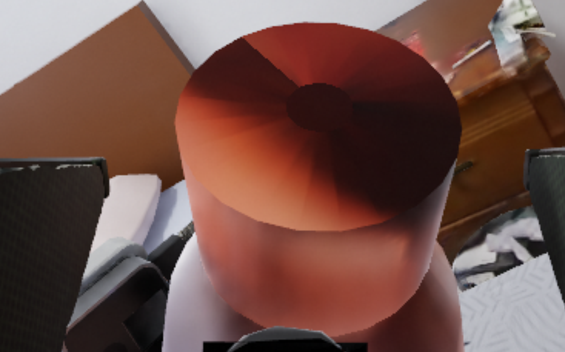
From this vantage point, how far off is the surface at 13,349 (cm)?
7.1 centimeters
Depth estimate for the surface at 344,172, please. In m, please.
0.076 meters
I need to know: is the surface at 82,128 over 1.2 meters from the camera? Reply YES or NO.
YES
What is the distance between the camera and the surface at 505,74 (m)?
1.041 meters
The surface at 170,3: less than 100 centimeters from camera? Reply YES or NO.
NO
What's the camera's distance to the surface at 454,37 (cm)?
125.5 centimeters
